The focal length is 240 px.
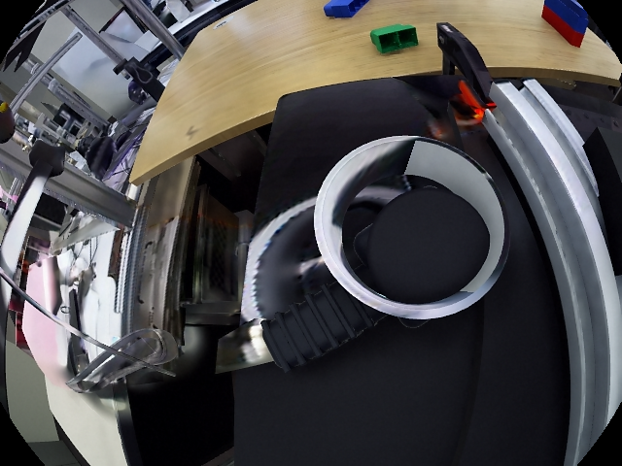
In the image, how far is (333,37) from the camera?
334mm

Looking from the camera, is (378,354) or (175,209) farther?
(175,209)

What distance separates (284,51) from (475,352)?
19.72 inches

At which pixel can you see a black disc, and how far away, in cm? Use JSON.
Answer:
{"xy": [426, 267], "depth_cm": 9.9}

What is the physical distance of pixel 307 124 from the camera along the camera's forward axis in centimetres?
19.9

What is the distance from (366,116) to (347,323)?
0.159m

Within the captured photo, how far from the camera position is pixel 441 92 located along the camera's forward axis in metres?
0.166

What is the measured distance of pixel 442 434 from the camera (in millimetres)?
97

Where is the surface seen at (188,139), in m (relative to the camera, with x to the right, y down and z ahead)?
(-0.214, -0.163, 0.365)

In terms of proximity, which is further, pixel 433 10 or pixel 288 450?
pixel 433 10

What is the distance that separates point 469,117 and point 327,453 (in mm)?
255

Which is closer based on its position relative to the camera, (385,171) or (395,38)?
(385,171)

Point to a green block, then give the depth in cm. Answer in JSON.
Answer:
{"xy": [400, 34], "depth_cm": 27.7}

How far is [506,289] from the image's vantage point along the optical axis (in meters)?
0.102

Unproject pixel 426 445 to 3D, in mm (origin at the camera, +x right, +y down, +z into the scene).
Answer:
(71, 131, 97)

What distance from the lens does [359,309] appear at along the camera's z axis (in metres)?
0.112

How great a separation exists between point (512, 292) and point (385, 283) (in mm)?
80

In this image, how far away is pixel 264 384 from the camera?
14.3cm

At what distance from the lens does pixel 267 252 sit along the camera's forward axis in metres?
0.173
